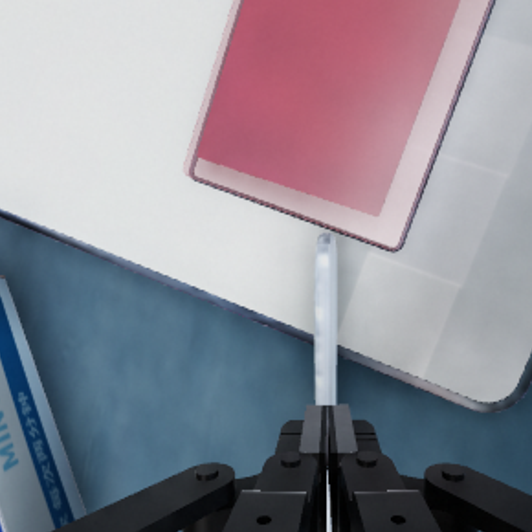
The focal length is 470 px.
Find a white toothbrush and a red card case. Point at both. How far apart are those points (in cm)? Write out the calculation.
White toothbrush: pixel (329, 329), depth ~ 16.0 cm
Red card case: pixel (277, 109), depth ~ 16.3 cm
Gap in the image plane ~ 7.8 cm
Depth gap = 16.3 - 16.0 = 0.3 cm
Distance = sqrt(gap in the image plane**2 + depth gap**2) = sqrt(7.8**2 + 0.3**2) = 7.8 cm
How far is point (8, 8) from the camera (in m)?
0.190
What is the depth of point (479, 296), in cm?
16.2
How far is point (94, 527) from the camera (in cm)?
8.5
